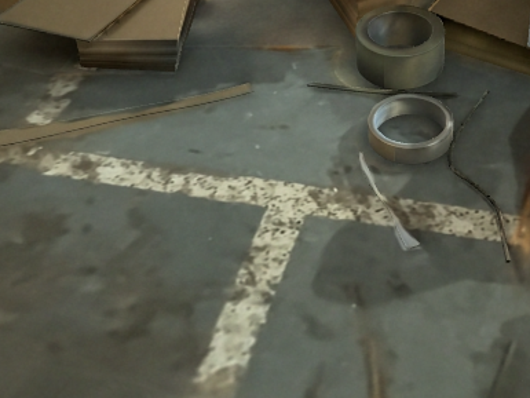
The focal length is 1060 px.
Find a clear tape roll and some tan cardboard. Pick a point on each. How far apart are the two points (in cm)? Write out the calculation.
Clear tape roll: pixel (443, 143), depth ~ 111.4 cm
Tan cardboard: pixel (61, 6), depth ~ 124.5 cm
Gap across the image ~ 47.3 cm
Depth gap = 124.5 - 111.4 = 13.1 cm
Straight-line distance = sqrt(gap across the image**2 + depth gap**2) = sqrt(47.3**2 + 13.1**2) = 49.1 cm
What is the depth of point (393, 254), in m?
1.018
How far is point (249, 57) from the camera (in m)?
1.251
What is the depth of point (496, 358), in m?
0.926
